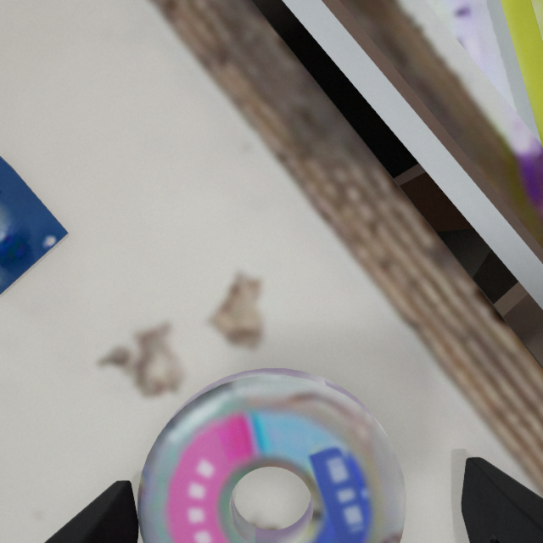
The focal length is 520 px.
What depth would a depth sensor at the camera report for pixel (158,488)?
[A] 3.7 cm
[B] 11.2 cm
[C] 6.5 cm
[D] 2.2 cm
[B]

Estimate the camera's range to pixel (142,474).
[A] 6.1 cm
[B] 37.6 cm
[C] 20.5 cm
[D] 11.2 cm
[D]

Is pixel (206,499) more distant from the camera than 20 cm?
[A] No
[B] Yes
[A]

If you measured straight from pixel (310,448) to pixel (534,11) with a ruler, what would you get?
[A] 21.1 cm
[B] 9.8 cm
[B]

